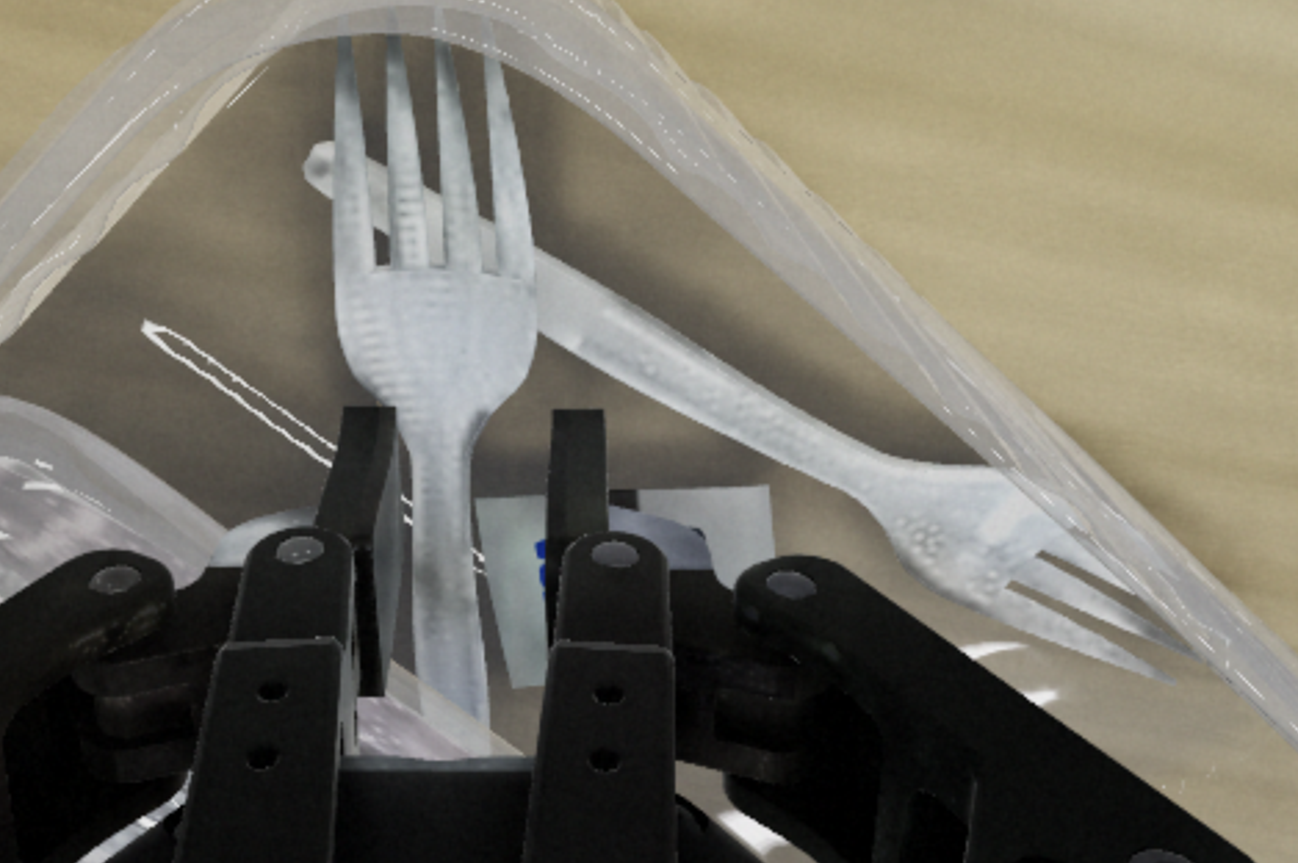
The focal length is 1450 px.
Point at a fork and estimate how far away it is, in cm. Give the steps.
Location: (391, 313)
Edge pixels: (362, 384), (525, 378)
Span in pixels = √((525 − 362)² + (384 − 378)²) = 163 px
True span ≈ 2.3 cm
Distance = focal length × true span ÷ span in pixels = 1450 × 2.3 ÷ 163 = 20.5 cm
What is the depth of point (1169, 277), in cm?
20.1
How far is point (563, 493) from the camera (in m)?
0.178
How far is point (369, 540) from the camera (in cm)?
16.7
